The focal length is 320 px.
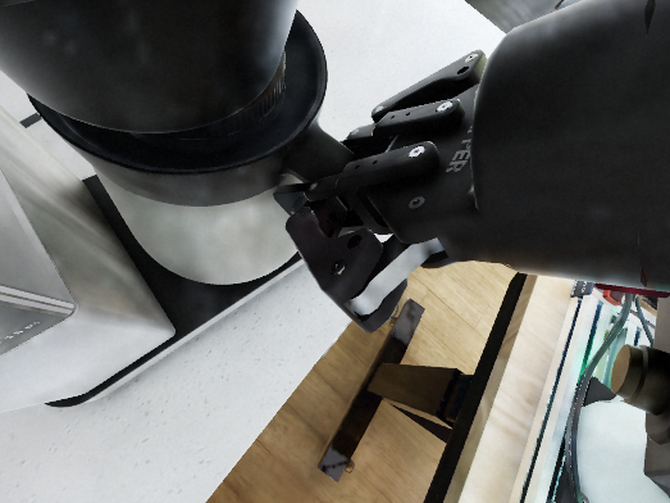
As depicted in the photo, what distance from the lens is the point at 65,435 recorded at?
0.276 m

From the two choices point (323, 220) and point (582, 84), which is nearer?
point (582, 84)

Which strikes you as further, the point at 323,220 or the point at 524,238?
the point at 323,220

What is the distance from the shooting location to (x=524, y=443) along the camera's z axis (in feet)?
1.518

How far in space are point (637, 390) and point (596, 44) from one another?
10.6 centimetres

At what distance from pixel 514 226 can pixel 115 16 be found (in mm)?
104

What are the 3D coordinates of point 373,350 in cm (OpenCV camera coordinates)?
(15.3, 37.5, 125.9)

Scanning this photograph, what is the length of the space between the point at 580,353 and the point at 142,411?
1.847 feet

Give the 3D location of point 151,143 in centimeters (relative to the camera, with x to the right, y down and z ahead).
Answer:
(-8.4, -5.1, 14.9)

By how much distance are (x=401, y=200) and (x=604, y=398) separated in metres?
0.546

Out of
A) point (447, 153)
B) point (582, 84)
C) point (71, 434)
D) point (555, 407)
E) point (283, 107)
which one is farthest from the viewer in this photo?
point (555, 407)

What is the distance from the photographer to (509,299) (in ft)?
1.999

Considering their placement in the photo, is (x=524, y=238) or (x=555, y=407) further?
(x=555, y=407)

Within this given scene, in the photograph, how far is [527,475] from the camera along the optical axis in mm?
436

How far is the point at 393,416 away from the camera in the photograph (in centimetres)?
120.7

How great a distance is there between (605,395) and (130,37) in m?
0.628

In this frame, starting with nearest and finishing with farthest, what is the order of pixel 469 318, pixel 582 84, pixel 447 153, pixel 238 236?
1. pixel 582 84
2. pixel 447 153
3. pixel 238 236
4. pixel 469 318

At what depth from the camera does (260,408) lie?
307mm

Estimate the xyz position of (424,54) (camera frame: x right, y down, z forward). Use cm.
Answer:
(14.4, -31.6, 48.7)

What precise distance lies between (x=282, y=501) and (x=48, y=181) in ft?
3.945

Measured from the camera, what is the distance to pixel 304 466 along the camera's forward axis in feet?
3.645

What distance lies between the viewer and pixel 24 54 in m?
0.083

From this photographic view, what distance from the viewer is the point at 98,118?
0.364 ft
